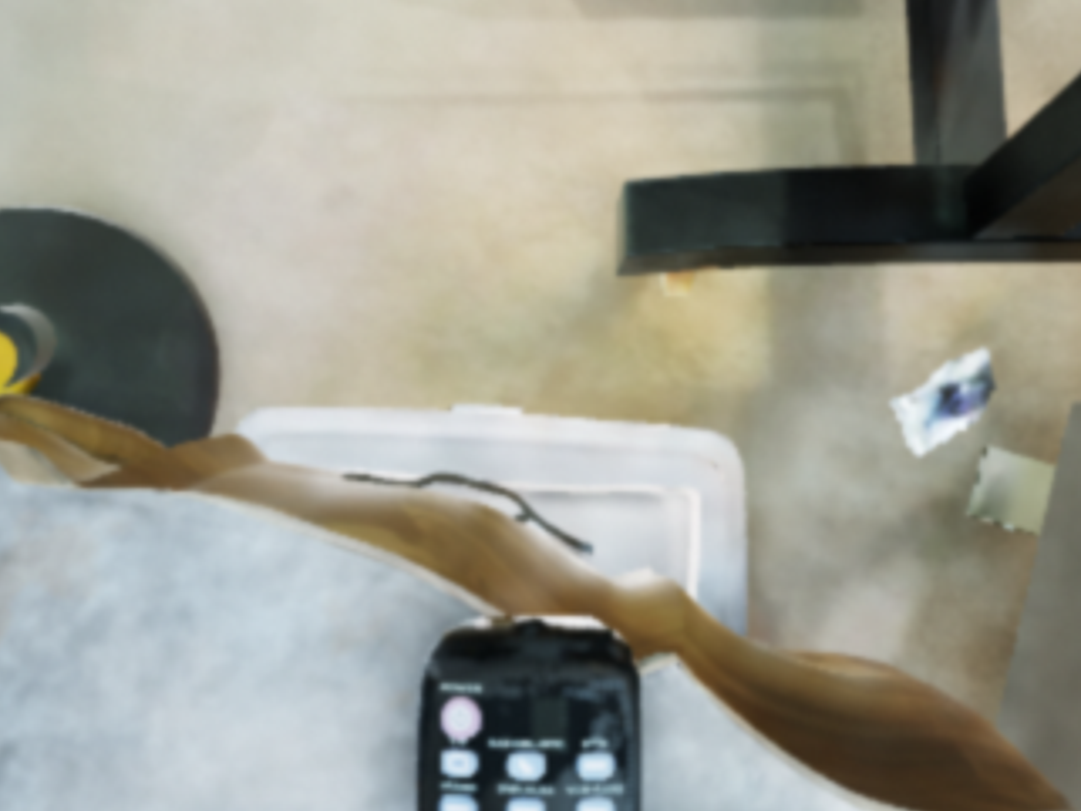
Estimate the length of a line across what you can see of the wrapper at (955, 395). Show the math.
Actual span ≈ 10.4 cm
Edge pixels: (903, 433), (990, 370)
Apparent span = √((990 - 903)² + (433 - 370)²) = 107 px
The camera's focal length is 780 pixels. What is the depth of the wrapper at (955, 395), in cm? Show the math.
Distance from the camera = focal length · actual span / apparent span = 780 · 10.4 / 107 = 75.8 cm
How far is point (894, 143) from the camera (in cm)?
79.6
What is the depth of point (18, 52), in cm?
79.9
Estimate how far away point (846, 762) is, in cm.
26.0
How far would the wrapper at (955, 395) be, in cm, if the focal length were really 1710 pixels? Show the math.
Distance from the camera = focal length · actual span / apparent span = 1710 · 10.4 / 107 = 166.2 cm
